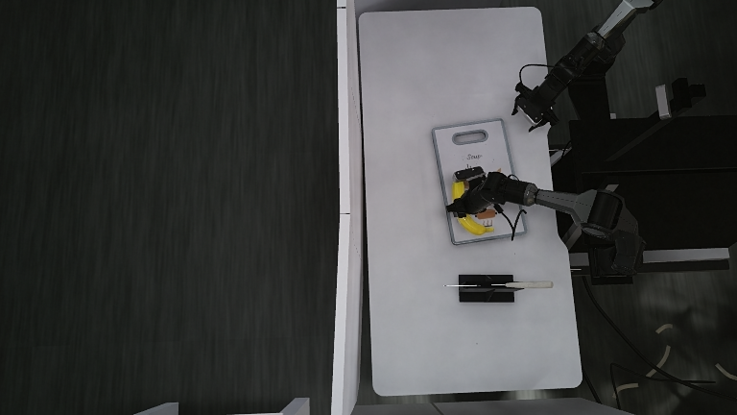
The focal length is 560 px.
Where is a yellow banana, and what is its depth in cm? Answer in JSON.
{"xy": [479, 230], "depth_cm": 157.0}
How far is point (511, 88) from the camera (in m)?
1.758
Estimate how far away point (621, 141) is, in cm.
158.8
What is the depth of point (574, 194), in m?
1.274
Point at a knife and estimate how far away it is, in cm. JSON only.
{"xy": [533, 284], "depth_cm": 147.6}
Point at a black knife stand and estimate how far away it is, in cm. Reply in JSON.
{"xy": [487, 285], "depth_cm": 155.2}
